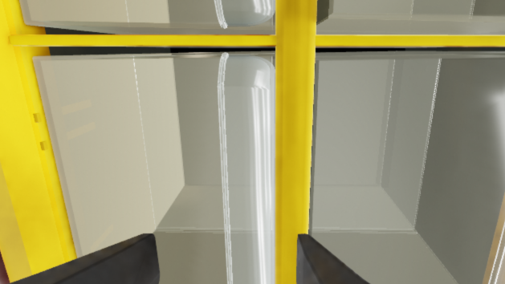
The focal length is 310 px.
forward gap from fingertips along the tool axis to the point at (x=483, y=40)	3.3 cm
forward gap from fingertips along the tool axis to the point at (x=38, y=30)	4.4 cm
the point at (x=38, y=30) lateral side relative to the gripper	left
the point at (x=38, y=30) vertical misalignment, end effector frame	up: 5.8 cm
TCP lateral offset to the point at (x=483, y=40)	right: 7.7 cm
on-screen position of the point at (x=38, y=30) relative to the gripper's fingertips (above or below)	above
